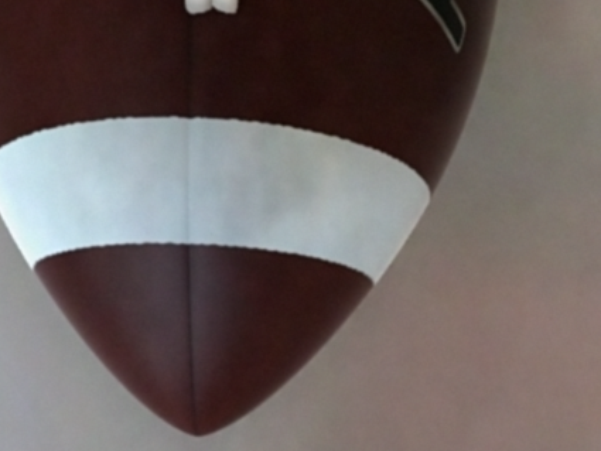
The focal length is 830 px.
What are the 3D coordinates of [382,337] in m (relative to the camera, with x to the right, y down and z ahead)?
(0.028, 0.039, 0.287)

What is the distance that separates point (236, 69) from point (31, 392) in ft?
0.520

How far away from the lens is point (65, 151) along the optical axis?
0.169 meters

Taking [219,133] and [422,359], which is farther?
[422,359]

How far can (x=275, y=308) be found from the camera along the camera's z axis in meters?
0.180

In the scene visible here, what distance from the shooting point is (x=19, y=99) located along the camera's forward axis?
0.564 ft

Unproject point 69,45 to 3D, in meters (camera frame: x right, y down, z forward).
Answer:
(-0.045, -0.035, 0.163)

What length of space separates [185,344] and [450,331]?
0.135 metres

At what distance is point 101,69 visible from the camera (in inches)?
6.38

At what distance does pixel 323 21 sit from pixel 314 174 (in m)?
0.030

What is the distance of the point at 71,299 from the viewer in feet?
0.612

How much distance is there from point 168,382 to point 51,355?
0.342 feet

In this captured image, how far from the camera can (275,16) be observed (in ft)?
0.528

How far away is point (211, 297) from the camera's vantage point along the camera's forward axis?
0.572 feet

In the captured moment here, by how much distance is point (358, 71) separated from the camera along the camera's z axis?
170 millimetres

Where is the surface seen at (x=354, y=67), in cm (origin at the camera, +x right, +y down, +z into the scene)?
(1.1, -3.1, 16.9)

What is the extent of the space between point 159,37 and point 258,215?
1.56 inches

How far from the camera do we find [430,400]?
11.16 inches

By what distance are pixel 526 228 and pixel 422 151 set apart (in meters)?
0.127
